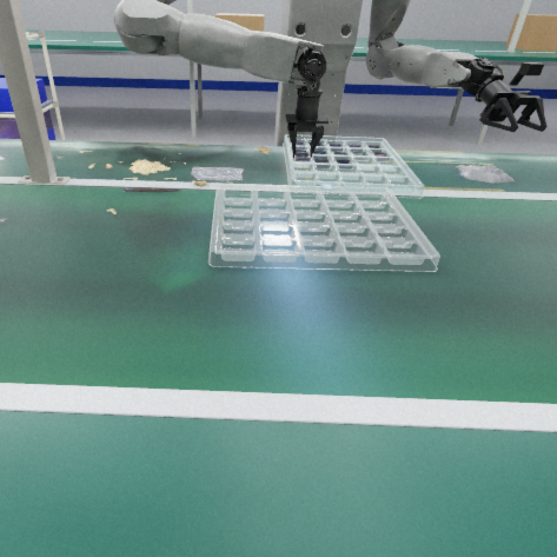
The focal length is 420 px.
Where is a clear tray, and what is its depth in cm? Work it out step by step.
Location: (290, 237)
Edges: (211, 225), (421, 229)
Size in pixels = sqrt((421 - 211)**2 + (229 - 225)**2) = 210 px
True size ~ 39.3 cm
Distance = focal length * true size / size in pixels = 420 * 39.3 / 210 = 78.6 cm
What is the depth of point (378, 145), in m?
1.264
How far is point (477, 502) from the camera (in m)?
0.391
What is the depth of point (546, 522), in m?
0.377
